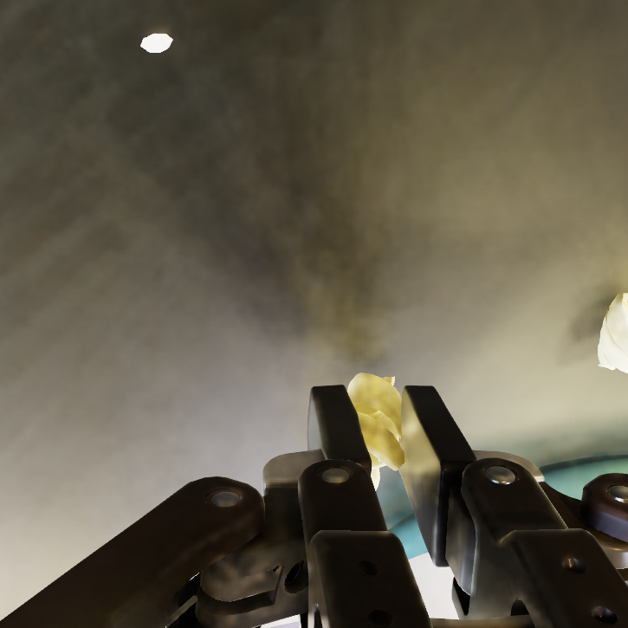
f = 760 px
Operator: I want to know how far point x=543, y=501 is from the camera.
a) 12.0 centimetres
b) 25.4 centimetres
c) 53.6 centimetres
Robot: a
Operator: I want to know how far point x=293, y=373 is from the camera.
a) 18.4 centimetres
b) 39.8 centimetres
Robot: a
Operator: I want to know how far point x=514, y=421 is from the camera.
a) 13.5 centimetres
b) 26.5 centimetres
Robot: b
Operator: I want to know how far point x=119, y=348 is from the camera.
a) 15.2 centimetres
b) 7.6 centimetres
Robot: a
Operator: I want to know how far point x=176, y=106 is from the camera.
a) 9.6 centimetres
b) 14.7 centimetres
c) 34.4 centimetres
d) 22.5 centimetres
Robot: a
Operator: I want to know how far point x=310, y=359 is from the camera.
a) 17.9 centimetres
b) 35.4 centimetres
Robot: a
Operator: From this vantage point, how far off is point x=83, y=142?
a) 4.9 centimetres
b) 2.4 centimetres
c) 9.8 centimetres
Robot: c
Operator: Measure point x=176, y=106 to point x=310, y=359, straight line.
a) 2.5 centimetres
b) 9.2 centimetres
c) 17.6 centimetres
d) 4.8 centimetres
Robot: b
